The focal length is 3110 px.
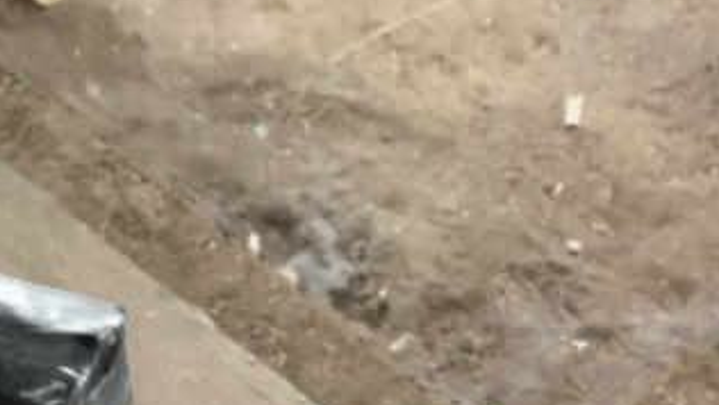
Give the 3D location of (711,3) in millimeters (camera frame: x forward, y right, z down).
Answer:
(2716, 306, -173)

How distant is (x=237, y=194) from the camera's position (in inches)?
99.60

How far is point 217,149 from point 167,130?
48 mm

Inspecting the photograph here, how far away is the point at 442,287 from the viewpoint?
8.042ft

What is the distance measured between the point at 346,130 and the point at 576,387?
321 millimetres

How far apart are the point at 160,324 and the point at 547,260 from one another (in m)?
0.47

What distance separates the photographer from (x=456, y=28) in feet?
8.77

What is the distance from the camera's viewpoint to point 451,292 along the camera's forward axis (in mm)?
2448

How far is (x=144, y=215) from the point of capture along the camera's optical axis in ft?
8.26

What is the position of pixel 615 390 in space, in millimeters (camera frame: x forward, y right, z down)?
(2393, 197, 145)

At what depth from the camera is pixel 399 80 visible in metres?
2.61

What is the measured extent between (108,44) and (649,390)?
58.4 cm

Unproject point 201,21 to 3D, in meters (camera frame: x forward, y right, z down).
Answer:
(2.673, -0.136, -0.155)

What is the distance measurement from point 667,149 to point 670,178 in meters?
0.04

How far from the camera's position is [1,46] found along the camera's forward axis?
8.722 ft

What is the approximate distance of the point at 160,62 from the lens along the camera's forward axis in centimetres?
263.8

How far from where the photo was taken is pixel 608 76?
2636 mm

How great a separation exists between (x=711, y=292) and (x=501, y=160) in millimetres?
211
